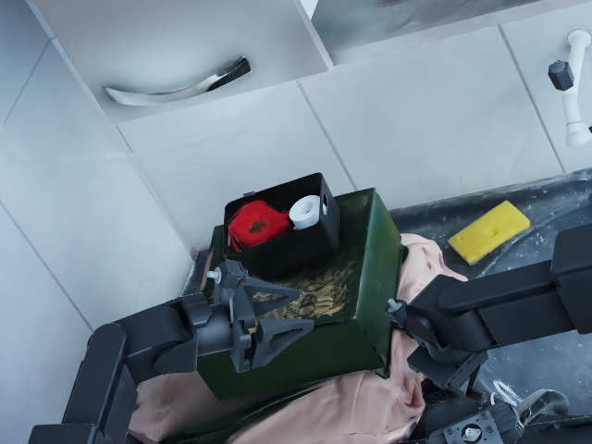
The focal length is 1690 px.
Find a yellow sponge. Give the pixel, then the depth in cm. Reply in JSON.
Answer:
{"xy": [485, 238], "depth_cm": 249.9}

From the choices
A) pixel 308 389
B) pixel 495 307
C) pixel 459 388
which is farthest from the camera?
pixel 308 389

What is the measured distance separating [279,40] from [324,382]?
1.573 ft

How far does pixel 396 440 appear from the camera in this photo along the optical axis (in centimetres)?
223.5

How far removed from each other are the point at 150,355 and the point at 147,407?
1.735 ft

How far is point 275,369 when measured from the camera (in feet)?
7.471

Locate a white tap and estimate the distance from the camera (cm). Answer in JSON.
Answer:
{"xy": [565, 77], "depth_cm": 223.6}

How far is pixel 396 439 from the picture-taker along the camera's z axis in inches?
87.98

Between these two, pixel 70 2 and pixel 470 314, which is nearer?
pixel 470 314

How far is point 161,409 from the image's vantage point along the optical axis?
2454 mm

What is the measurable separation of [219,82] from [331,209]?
0.877ft

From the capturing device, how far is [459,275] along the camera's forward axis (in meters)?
2.464

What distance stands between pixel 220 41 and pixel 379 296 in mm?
416

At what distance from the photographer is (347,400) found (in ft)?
7.286

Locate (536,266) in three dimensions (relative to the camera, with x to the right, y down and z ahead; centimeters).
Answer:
(28.0, 5.2, 195.9)

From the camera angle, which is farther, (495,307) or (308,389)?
(308,389)

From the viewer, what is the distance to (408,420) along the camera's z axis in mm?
2244

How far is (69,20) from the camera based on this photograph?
7.046 ft

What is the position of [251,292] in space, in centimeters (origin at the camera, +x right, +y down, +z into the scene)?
(-5.4, 8.5, 203.7)
